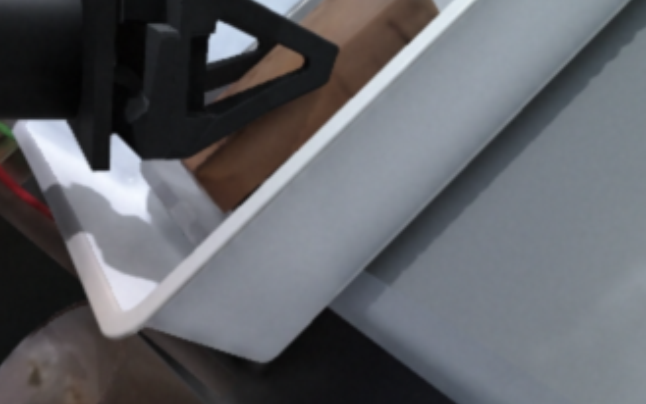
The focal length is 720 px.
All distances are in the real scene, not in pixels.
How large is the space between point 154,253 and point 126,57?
0.284 ft

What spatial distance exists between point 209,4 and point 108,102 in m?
0.047

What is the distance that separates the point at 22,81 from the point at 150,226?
0.143m

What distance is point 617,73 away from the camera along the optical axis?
27.8cm

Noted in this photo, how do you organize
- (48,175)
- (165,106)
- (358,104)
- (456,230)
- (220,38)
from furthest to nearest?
(220,38), (48,175), (456,230), (165,106), (358,104)

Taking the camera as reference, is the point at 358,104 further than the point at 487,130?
No

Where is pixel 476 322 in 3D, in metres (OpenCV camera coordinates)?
(0.050, 0.039, 0.238)

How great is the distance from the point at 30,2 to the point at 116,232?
110 millimetres

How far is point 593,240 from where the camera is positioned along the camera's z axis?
0.234 metres

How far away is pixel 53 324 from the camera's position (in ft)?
3.271

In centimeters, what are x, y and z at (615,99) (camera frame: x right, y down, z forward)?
(10.9, -3.8, 27.0)

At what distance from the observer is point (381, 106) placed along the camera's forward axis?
9.47 inches

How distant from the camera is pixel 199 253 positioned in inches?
8.68

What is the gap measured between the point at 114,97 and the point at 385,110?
10.5 cm

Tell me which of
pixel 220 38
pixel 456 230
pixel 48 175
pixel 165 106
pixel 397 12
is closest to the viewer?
pixel 165 106

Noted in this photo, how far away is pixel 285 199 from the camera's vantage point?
0.235 meters

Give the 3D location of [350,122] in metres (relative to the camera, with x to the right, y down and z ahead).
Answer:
(0.009, -0.025, 0.226)

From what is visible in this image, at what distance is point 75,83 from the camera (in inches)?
9.81

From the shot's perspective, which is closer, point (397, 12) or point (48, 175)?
point (397, 12)

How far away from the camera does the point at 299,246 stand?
25.1 cm

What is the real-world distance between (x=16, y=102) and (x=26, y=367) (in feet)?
2.798

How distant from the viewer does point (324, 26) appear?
315 mm

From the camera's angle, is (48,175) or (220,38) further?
(220,38)
